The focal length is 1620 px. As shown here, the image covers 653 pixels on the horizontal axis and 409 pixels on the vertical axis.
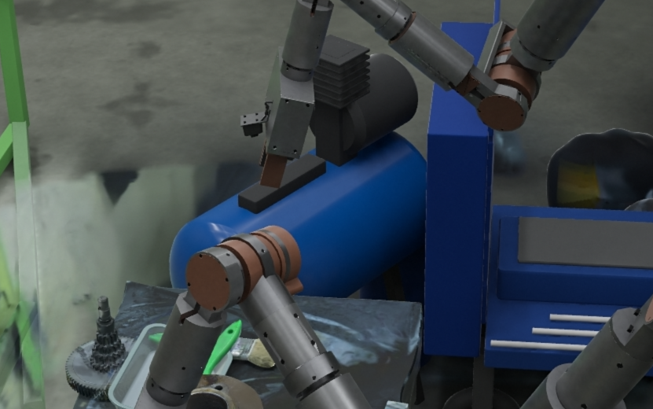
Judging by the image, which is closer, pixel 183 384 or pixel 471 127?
pixel 183 384

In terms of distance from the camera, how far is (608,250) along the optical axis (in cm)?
286.1

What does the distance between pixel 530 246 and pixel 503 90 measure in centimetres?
81.4

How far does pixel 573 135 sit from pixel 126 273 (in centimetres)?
117.3

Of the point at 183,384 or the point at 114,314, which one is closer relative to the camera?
the point at 183,384

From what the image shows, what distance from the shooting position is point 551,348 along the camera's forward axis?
273.6 cm

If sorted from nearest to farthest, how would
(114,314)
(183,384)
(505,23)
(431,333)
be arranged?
1. (183,384)
2. (505,23)
3. (431,333)
4. (114,314)

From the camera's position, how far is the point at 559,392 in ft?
4.210

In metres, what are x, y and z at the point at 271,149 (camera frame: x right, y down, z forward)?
(-0.070, -0.071, 2.057)

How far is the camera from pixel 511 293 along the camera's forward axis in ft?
9.365

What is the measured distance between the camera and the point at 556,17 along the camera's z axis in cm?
202.3

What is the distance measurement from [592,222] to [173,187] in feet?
3.856

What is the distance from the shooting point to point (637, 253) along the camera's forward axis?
112.24 inches

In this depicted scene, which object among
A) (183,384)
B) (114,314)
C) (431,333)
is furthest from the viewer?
(114,314)

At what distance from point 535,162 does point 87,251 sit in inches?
42.40

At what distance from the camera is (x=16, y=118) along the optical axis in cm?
392.6

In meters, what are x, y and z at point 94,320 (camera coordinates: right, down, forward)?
(-0.476, 0.238, 3.316)

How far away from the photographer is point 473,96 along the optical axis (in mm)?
2116

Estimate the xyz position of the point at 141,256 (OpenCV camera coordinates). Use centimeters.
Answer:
(-40.4, 11.4, 351.4)

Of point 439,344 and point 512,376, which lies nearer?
point 439,344

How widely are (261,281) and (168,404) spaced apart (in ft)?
0.507

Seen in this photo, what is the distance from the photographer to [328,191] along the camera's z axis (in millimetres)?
2749

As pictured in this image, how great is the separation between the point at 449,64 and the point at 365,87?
680mm
